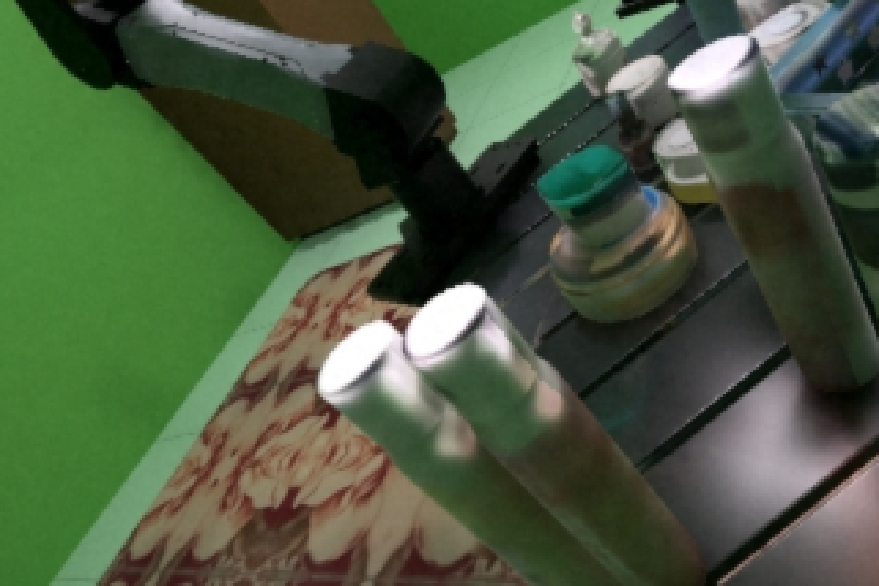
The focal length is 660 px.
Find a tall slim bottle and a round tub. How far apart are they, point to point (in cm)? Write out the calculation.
Tall slim bottle: pixel (628, 529), depth ≈ 21.5 cm
Round tub: pixel (598, 277), depth ≈ 36.2 cm
Difference in the image plane ≈ 8.7 cm
Depth difference = 36.2 - 21.5 = 14.7 cm
Distance = sqrt(difference in the image plane^2 + depth difference^2) = sqrt(8.7^2 + 14.7^2) = 17.1 cm
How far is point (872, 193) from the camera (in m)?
0.20
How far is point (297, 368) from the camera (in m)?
1.80
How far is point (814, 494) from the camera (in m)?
0.25
